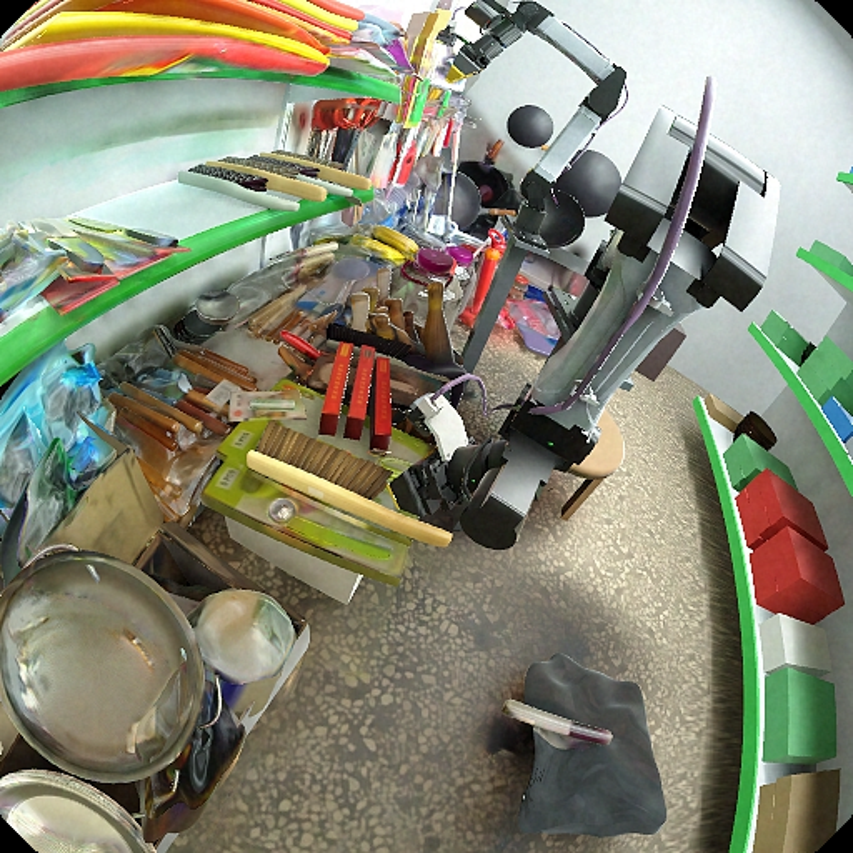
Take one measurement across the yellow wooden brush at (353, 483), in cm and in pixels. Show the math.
Physical size: about 8.3 cm
Opposite edges: (343, 509), (364, 459)
Apparent size = sqrt((364 - 343)^2 + (509 - 459)^2) = 54 px
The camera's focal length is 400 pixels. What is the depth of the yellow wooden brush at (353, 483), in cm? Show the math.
Distance from the camera = focal length * physical size / apparent size = 400 * 8.3 / 54 = 61.5 cm
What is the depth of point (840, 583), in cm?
64.2
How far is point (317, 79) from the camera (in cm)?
43.4
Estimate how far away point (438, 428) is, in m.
0.448
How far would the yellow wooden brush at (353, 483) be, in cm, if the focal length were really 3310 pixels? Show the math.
Distance from the camera = focal length * physical size / apparent size = 3310 * 8.3 / 54 = 508.8 cm
